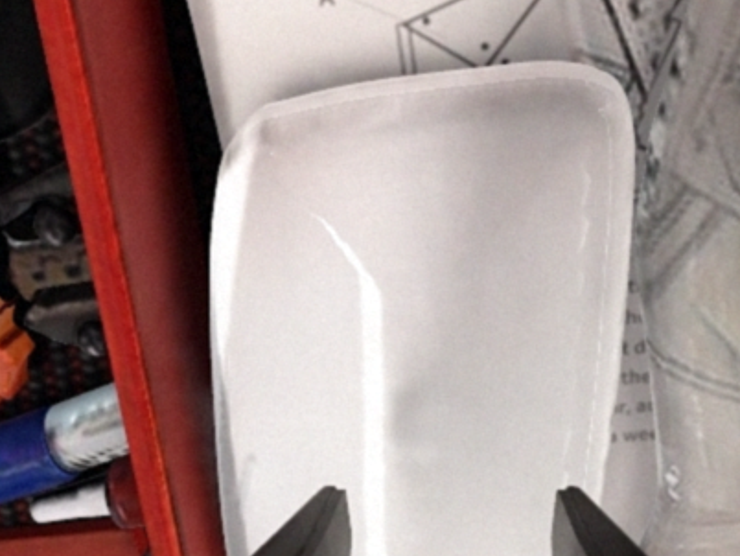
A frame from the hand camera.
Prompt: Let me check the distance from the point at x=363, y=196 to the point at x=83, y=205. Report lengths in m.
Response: 0.036 m or so.

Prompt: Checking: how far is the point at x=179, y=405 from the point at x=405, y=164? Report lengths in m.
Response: roughly 0.048 m

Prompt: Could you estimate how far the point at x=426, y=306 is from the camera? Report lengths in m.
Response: The point at x=426, y=306 sits about 0.140 m away.

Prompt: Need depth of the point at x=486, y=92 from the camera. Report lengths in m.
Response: Roughly 0.135 m from the viewpoint.

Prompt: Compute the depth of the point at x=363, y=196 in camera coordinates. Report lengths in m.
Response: I'd say 0.138 m.

